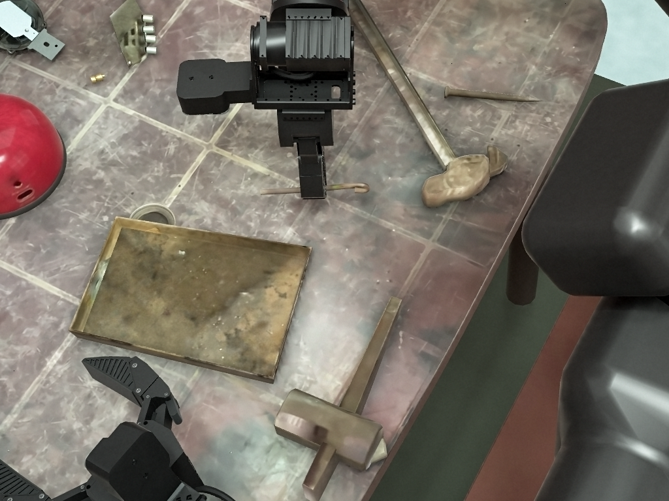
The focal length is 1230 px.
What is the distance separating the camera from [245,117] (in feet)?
5.035

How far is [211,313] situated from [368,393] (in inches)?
8.01

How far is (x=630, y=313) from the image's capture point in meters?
0.834

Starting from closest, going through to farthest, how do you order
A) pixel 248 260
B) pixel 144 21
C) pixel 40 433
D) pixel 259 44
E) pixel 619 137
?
pixel 619 137, pixel 259 44, pixel 40 433, pixel 248 260, pixel 144 21

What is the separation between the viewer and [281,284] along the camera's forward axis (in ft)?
4.604

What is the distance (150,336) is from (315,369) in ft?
0.622

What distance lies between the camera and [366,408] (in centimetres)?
132.6

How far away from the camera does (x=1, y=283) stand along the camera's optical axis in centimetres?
142.6

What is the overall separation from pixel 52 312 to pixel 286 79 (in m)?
0.408

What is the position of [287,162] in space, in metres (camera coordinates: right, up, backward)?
(-0.057, 0.108, -1.497)

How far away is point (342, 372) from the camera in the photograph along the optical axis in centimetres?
134.9

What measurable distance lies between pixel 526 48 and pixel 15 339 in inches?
28.64

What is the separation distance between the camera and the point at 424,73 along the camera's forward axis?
5.112ft

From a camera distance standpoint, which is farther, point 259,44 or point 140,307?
point 140,307

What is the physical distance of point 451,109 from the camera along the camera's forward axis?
152.7 centimetres

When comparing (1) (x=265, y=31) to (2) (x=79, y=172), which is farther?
(2) (x=79, y=172)

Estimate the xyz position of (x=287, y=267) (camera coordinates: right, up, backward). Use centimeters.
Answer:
(-5.4, -1.9, -141.5)
